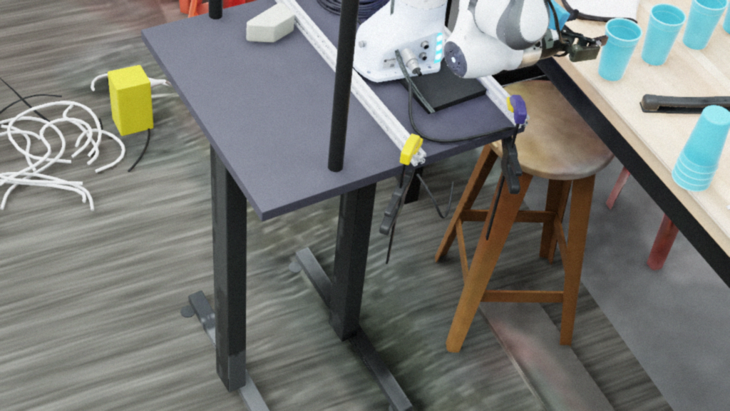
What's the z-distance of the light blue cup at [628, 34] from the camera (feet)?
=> 7.5
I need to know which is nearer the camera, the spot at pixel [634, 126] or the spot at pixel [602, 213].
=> spot at pixel [634, 126]
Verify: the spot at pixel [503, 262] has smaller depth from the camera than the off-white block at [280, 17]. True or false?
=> false
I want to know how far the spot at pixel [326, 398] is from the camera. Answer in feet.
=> 9.6
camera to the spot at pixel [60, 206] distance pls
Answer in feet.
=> 10.8
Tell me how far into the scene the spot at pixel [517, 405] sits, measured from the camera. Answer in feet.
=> 9.7
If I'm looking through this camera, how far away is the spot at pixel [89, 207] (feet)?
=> 10.8
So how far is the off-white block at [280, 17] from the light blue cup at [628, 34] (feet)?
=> 2.4
